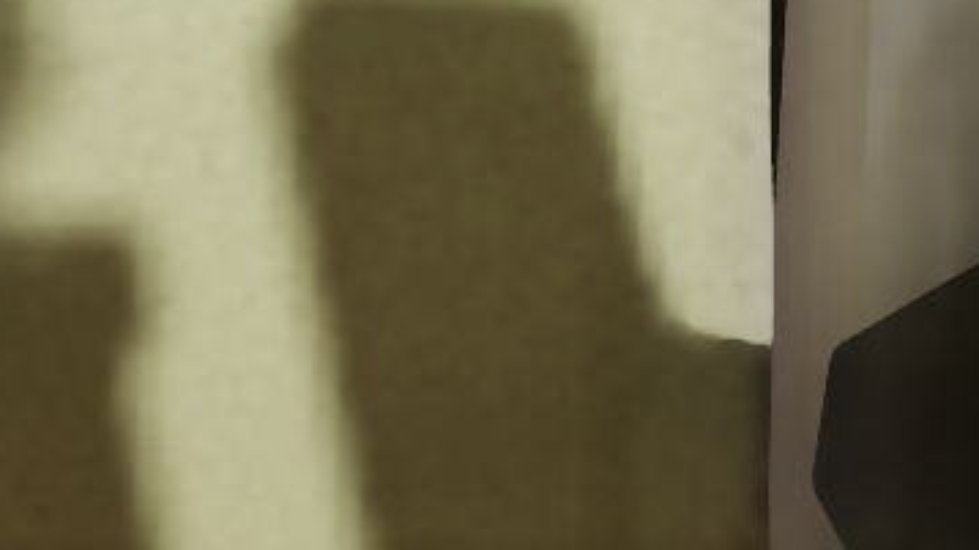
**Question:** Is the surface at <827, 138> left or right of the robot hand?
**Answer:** right

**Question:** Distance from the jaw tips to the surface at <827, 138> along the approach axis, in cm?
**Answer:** 2.7 centimetres

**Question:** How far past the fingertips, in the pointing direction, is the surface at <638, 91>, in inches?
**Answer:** 0.4 inches

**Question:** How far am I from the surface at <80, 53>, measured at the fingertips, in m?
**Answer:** 0.029 metres

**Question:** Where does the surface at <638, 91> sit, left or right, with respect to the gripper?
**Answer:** right

